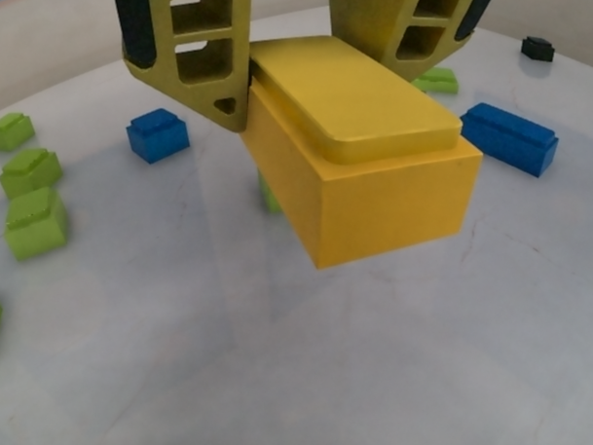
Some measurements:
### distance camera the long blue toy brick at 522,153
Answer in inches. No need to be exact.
10 in

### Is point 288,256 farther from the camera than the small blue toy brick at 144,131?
no

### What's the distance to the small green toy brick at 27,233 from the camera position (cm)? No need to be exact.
21 cm

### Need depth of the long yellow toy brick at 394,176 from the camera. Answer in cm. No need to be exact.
7 cm

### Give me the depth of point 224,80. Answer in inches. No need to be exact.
4 in

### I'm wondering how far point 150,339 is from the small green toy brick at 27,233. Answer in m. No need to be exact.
0.10 m

